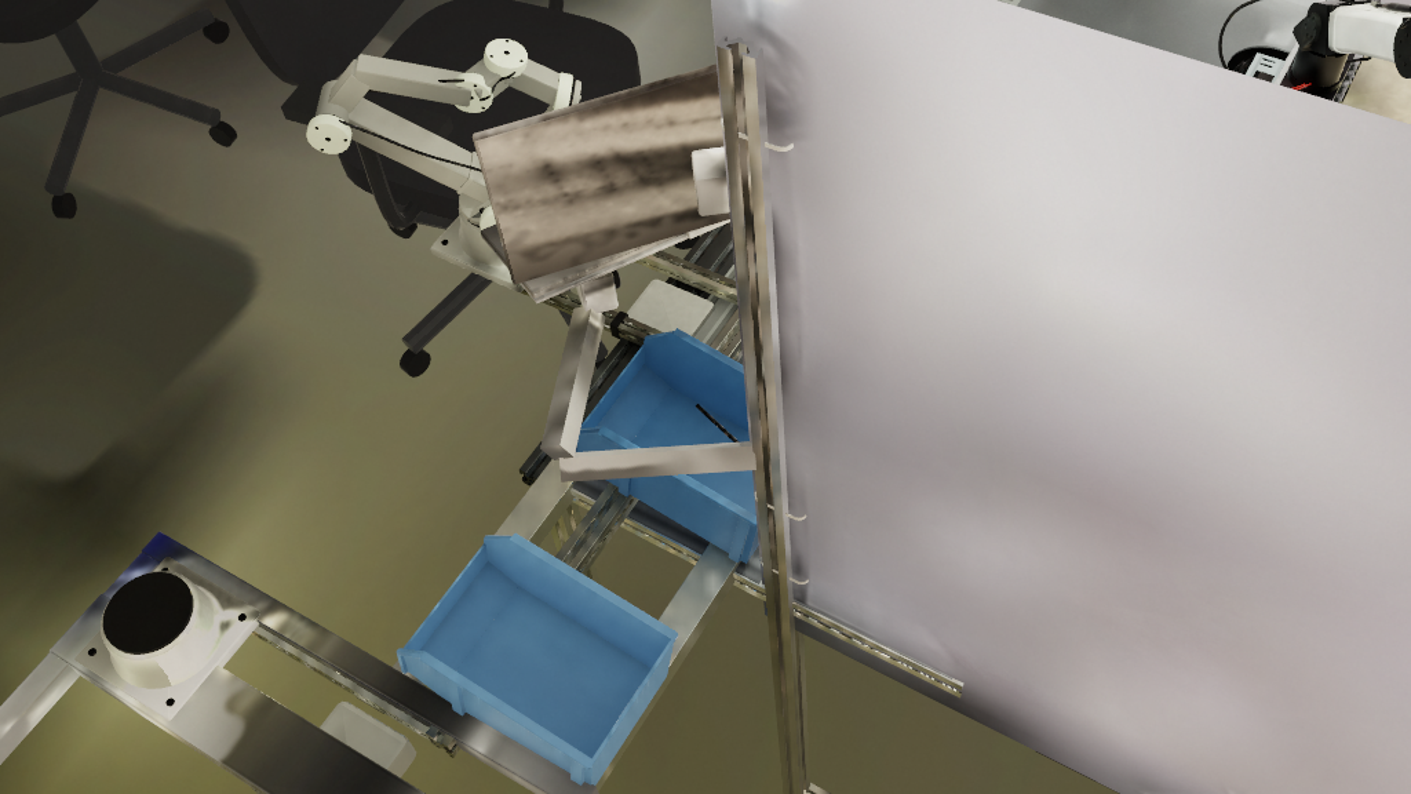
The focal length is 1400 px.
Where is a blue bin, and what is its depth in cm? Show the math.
Pixel: (549, 619)
Endpoints: (443, 596), (639, 716)
Apparent size = √((639 - 443)² + (716 - 596)²) = 230 px
True size ≈ 24.0 cm
Distance = focal length × true size / apparent size = 1400 × 24.0 / 230 = 146.1 cm
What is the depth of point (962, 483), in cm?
116.0
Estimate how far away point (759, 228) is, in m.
1.02
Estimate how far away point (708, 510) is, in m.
1.49
